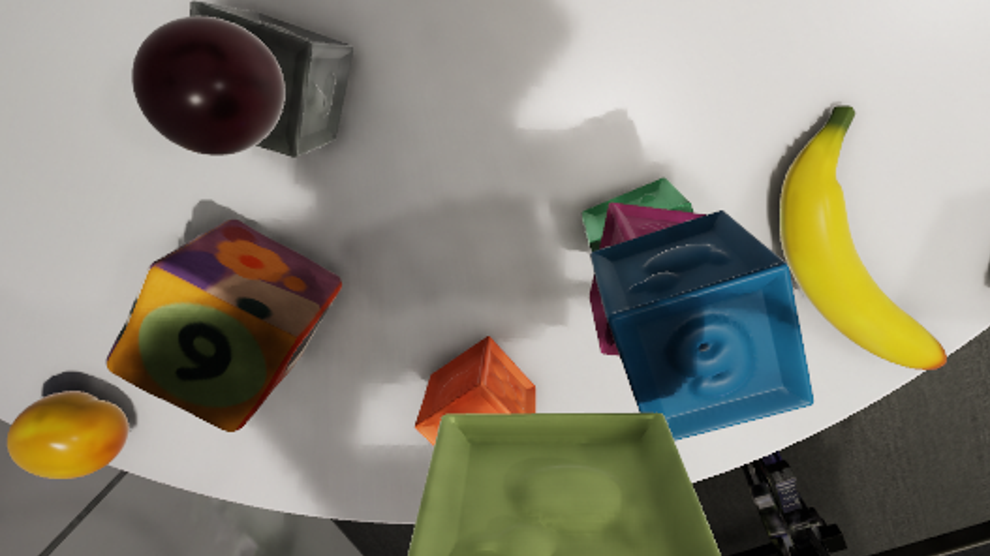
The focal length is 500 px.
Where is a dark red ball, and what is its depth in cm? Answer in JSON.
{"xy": [183, 76], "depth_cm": 18.1}
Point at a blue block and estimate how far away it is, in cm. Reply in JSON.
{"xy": [696, 361], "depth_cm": 15.9}
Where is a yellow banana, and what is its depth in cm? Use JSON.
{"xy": [814, 203], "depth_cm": 27.2}
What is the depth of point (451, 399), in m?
0.31
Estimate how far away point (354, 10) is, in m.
0.27
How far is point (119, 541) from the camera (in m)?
0.92
